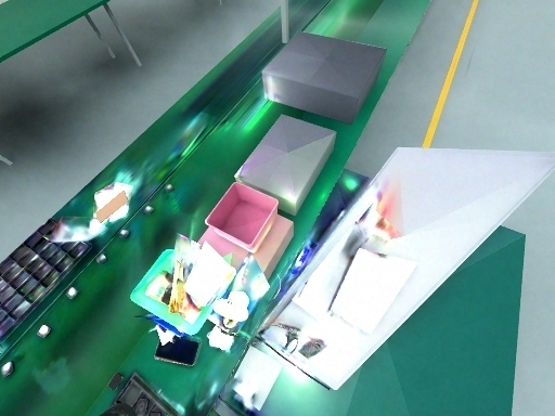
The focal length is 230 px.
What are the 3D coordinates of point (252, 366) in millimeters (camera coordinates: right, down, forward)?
(-98, 613, 896)

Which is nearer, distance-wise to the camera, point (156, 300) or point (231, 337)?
point (156, 300)

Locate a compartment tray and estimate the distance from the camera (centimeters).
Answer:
(38,276), 107.9 centimeters

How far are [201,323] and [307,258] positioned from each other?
51.9cm

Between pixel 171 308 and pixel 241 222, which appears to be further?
pixel 241 222

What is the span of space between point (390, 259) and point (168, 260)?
0.926 meters

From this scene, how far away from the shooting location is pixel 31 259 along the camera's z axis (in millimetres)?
1104

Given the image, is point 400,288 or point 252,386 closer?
point 252,386

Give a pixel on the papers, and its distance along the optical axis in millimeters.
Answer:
(206, 283), 837 millimeters

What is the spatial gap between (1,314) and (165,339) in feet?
2.525

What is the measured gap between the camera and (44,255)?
1.130 m

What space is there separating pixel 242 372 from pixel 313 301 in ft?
1.255

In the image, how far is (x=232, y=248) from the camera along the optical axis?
0.925 m

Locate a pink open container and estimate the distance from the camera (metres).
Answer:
(256, 218), 0.980 metres

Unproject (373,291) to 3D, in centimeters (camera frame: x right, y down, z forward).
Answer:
(39.3, 34.4, 95.1)

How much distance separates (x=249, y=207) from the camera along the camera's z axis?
1.007m

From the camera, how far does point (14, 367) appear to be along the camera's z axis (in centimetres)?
90.4

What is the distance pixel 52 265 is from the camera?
1084 millimetres

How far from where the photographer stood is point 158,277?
2.849 feet

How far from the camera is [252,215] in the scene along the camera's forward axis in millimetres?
988
